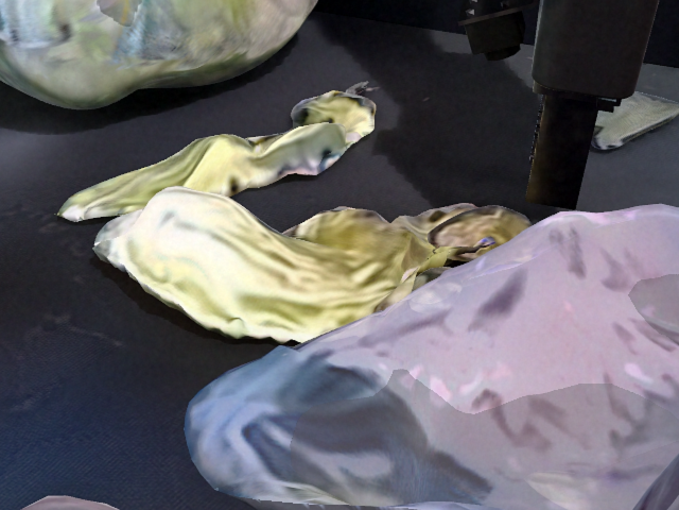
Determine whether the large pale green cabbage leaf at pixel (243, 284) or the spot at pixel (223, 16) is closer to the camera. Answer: the large pale green cabbage leaf at pixel (243, 284)
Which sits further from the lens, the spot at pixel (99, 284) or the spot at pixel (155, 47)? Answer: the spot at pixel (155, 47)
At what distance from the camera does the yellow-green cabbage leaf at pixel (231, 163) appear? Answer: about 686 millimetres
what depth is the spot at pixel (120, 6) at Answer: about 695 millimetres
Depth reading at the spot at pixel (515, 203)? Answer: about 647 millimetres
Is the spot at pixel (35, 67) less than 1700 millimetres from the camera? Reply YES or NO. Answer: YES
